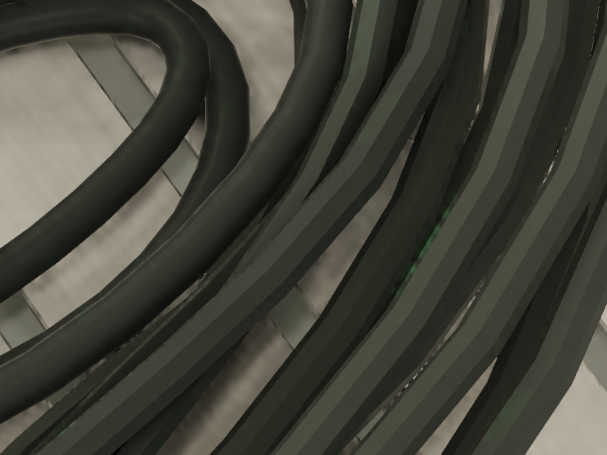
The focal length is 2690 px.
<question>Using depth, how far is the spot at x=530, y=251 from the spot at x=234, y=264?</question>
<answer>Roughly 1.4 inches.</answer>
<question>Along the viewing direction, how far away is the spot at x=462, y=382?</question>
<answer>Roughly 12.4 inches.</answer>
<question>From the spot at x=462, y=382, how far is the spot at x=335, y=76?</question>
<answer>Roughly 1.7 inches.</answer>
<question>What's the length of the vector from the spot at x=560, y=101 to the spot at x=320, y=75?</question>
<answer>Roughly 1.3 inches.</answer>
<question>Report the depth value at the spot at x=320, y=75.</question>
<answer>Roughly 13.1 inches.</answer>
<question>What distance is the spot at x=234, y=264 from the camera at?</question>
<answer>Roughly 12.9 inches.</answer>
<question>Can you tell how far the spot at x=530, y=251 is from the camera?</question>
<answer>Roughly 12.7 inches.</answer>
